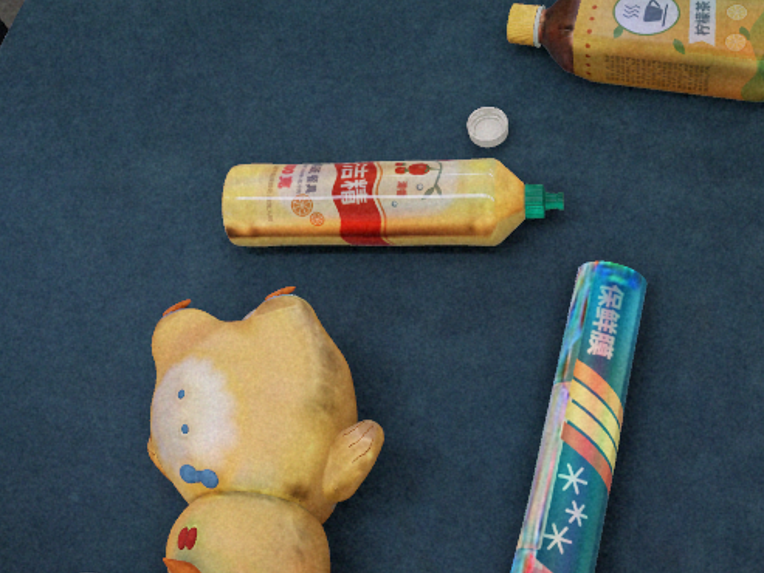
<question>How long is the yellow bottle located at (258, 197) in reality (millimetres)? Digits only.</question>
<answer>206</answer>
<question>Determine whether the yellow bottle located at (258, 197) is wider than 27 mm.</question>
<answer>yes</answer>
<question>I want to know how far the white bottle cap located at (490, 120) is from the camera. I need it in millimetres. Digits only.</question>
<answer>812</answer>
<question>How wide does the white bottle cap located at (490, 120) measure (millimetres)? Digits only.</question>
<answer>29</answer>
